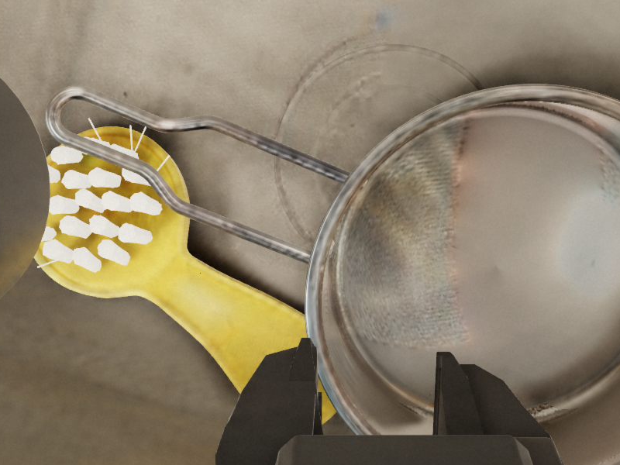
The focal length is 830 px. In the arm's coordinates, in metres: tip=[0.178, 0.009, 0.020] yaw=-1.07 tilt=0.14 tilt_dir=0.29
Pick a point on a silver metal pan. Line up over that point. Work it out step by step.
Silver metal pan: pixel (484, 192)
Where the gripper would land: (360, 298)
Gap right in the picture ≈ 0.031 m
Gap up in the picture ≈ 0.028 m
Picture right, in the arm's axes = (cos(yaw), sin(yaw)) = (cos(-1.07), sin(-1.07)) = (0.480, -0.877)
Picture up, in the arm's axes = (-sin(yaw), cos(yaw)) = (0.877, 0.480)
Move = gap right · picture right + gap up · picture up = 0.031 · (0.480, -0.877) + 0.028 · (0.877, 0.480) = (0.039, -0.014) m
Goal = tip + move = (0.178, 0.009) + (0.039, -0.014) = (0.217, -0.005) m
Distance to move = √(0.039² + (-0.014)²) = 0.041 m
Lined up to begin with (within 0.02 m)? 0.041 ≥ 0.02, so no
